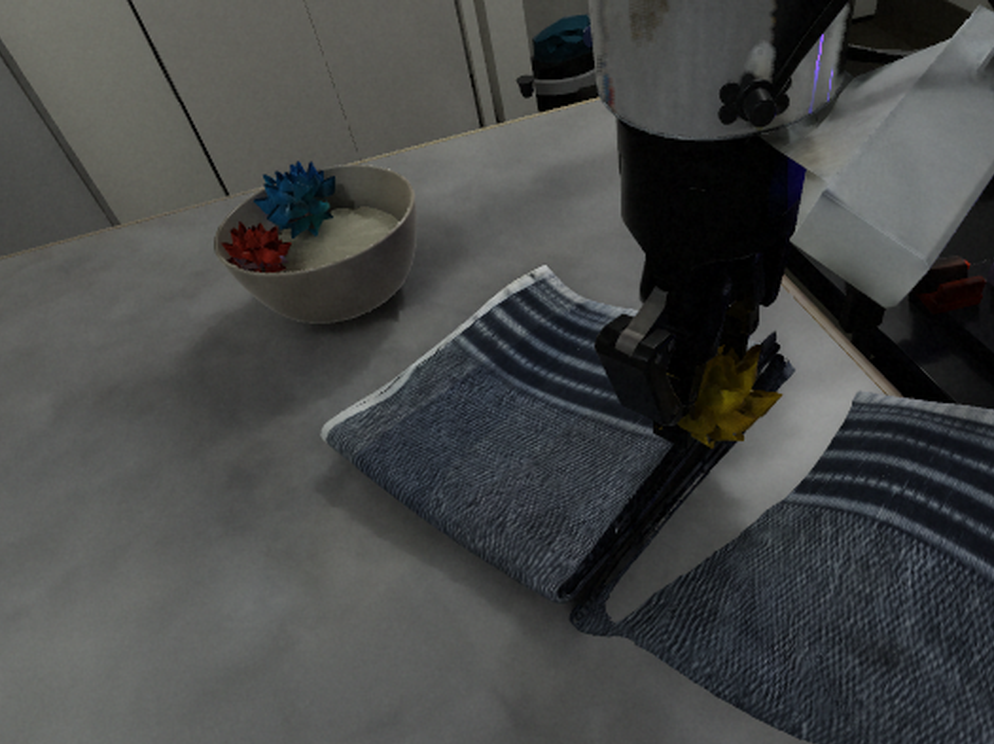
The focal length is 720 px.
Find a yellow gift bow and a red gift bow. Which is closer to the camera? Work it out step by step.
Yellow gift bow: pixel (718, 396), depth ≈ 36.3 cm
Red gift bow: pixel (260, 252), depth ≈ 52.1 cm
Compare the depths: 36.3 < 52.1
Answer: yellow gift bow
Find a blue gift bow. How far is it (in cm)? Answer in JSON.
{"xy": [284, 207], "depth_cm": 54.9}
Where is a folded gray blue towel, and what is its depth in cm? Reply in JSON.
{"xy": [966, 648], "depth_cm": 32.3}
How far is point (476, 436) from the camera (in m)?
0.440
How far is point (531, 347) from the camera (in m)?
0.500
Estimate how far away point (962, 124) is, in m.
0.226
